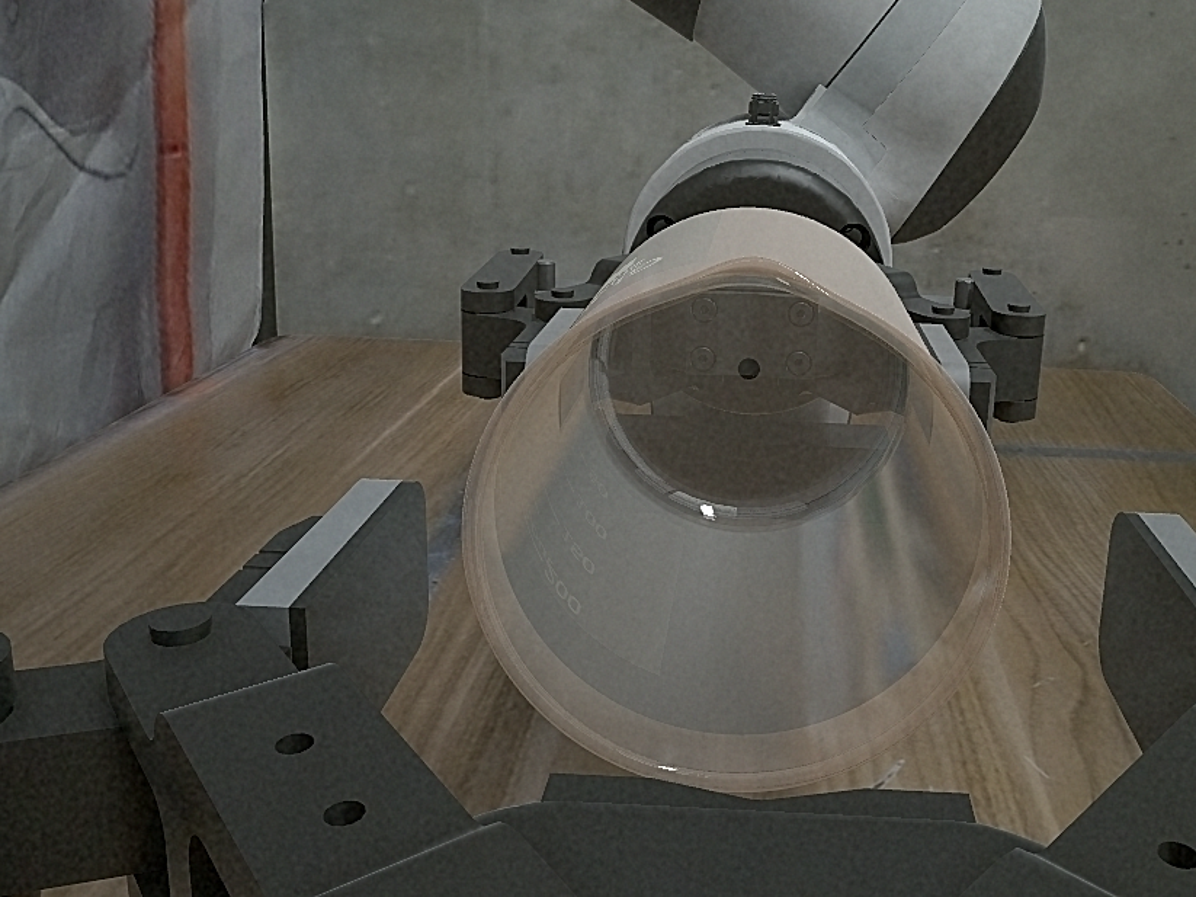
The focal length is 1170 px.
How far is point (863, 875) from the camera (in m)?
0.07
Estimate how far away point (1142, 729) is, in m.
0.13
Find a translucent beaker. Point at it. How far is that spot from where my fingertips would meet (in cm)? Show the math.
Where the fingertips would meet: at (764, 549), depth: about 15.2 cm
Translucent beaker: at (786, 473), depth: about 24.9 cm
Forward = object depth - fingertip depth = 24.9 - 15.2 = 9.7 cm
Right of the fingertips: about 0.6 cm
Down from the fingertips: about 0.1 cm
Total distance = sqrt(forward^2 + right^2 + down^2) = sqrt(9.7^2 + 0.6^2 + 0.1^2) = 9.7 cm
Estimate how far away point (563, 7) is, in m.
0.95
